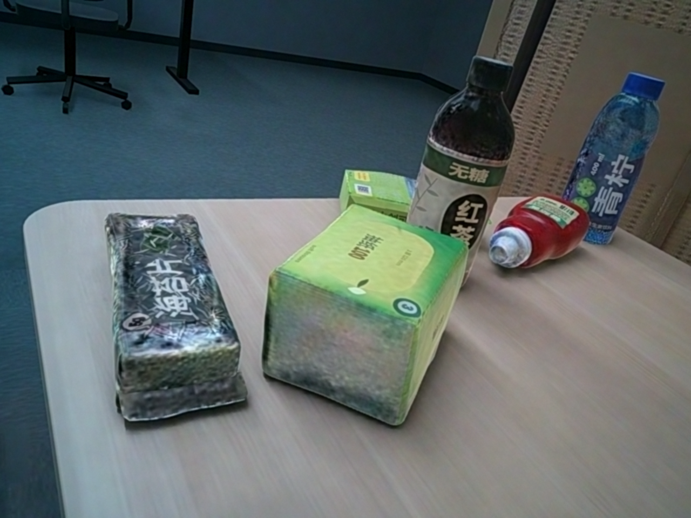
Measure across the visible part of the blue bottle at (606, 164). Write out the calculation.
Actual size ≈ 7.3 cm
Endpoints: (579, 153), (638, 178)
Apparent size = √((638 − 579)² + (178 − 153)²) = 64 px
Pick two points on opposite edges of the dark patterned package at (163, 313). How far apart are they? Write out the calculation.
Actual size ≈ 6.2 cm
Endpoints: (112, 317), (227, 310)
Apparent size = √((227 − 112)² + (317 − 310)²) = 115 px
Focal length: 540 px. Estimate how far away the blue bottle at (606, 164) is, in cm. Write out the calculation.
Distance from the camera = focal length × actual size ÷ apparent size = 540 × 7.3 ÷ 64 = 61.6 cm
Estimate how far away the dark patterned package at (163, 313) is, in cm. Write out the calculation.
Distance from the camera = focal length × actual size ÷ apparent size = 540 × 6.2 ÷ 115 = 29.1 cm
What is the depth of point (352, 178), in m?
0.58
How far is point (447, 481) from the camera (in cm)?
29.0
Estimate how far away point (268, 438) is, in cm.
28.9
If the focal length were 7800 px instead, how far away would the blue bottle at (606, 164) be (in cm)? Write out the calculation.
Distance from the camera = focal length × actual size ÷ apparent size = 7800 × 7.3 ÷ 64 = 889.7 cm
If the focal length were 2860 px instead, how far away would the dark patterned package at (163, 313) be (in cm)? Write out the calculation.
Distance from the camera = focal length × actual size ÷ apparent size = 2860 × 6.2 ÷ 115 = 154.2 cm
